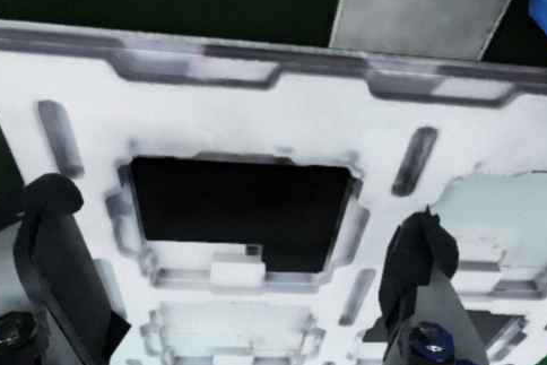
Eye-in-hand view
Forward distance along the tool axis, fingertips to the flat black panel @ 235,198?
2.6 centimetres
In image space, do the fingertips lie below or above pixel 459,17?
below
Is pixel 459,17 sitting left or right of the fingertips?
right
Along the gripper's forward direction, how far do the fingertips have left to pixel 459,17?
3.3 centimetres
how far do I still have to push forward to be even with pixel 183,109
1.9 centimetres
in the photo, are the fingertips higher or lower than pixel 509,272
higher
